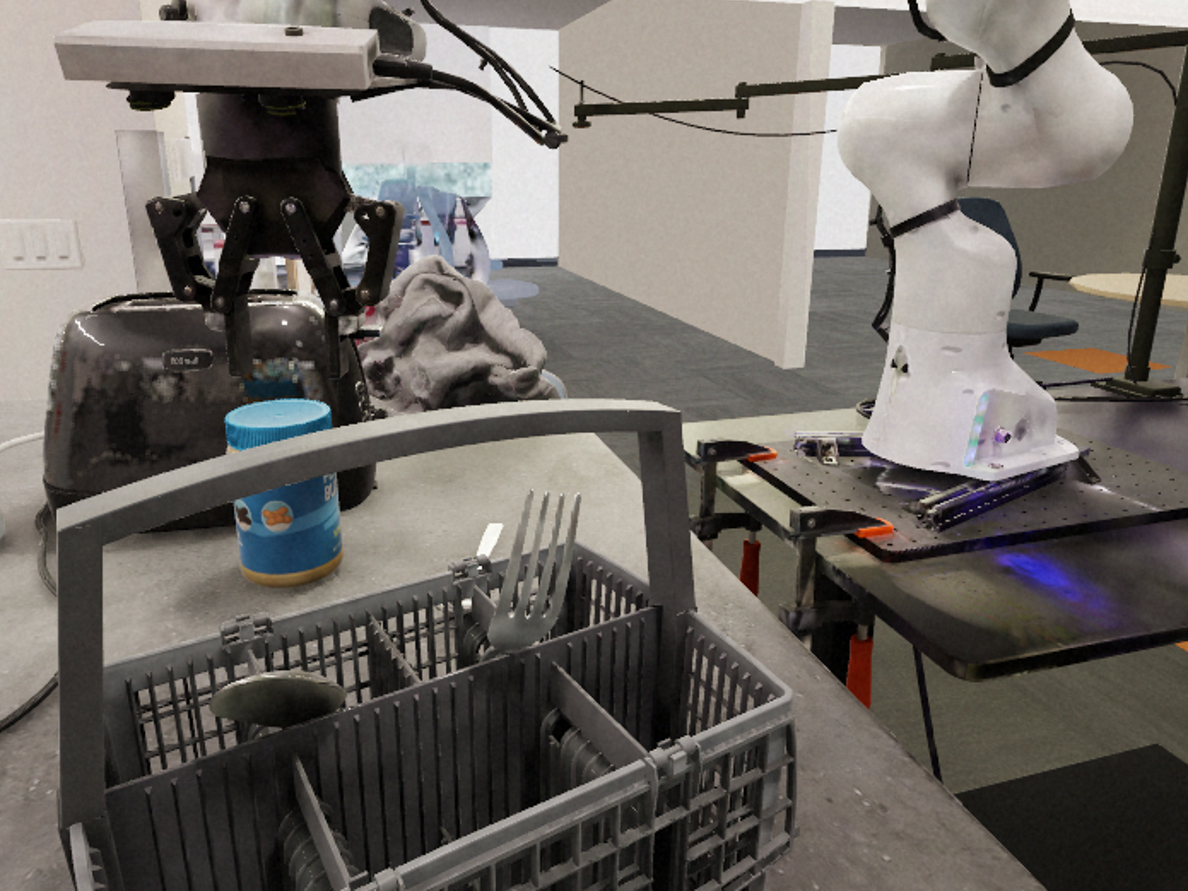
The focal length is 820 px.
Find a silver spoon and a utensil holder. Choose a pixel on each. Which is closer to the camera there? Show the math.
Silver spoon: at (301, 703), depth ≈ 28.2 cm
Utensil holder: at (491, 806), depth ≈ 32.1 cm
Depths: 28.2 < 32.1
Closer to the camera: silver spoon
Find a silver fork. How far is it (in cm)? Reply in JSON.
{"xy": [532, 626], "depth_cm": 29.4}
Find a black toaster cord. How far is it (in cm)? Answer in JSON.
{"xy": [41, 696], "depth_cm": 46.6}
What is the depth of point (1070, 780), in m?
1.346
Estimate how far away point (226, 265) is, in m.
0.459
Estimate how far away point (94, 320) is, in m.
0.654
